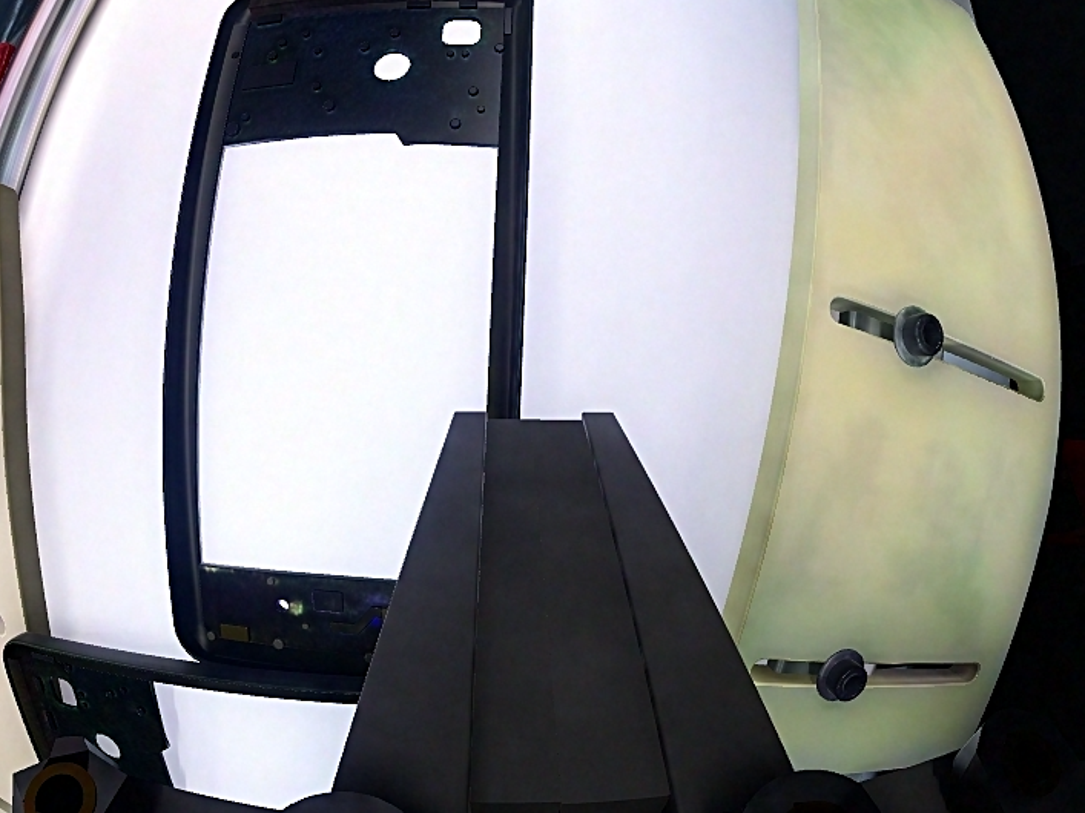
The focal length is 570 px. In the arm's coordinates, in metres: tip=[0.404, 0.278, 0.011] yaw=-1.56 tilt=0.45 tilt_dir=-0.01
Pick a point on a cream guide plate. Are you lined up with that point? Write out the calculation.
Cream guide plate: at (920, 154)
Spot straight below the gripper: (521, 463)
Offset right in the image: about 0.102 m
Offset up in the image: about 0.078 m
Image right, in the arm's axes = (cos(yaw), sin(yaw)) = (cos(-1.56), sin(-1.56)) = (0.011, -1.000)
Image up, in the arm's axes = (-sin(yaw), cos(yaw)) = (1.000, 0.011)
Move = offset right * image right + offset up * image up = 0.102 * (0.011, -1.000) + 0.078 * (1.000, 0.011) = (0.079, -0.101) m
Goal = tip + move = (0.404, 0.278) + (0.079, -0.101) = (0.483, 0.177) m
Length of the move = sqrt(0.079^2 + (-0.101)^2) = 0.128 m
Lined up (within 0.02 m)? 0.128 >= 0.02, so no
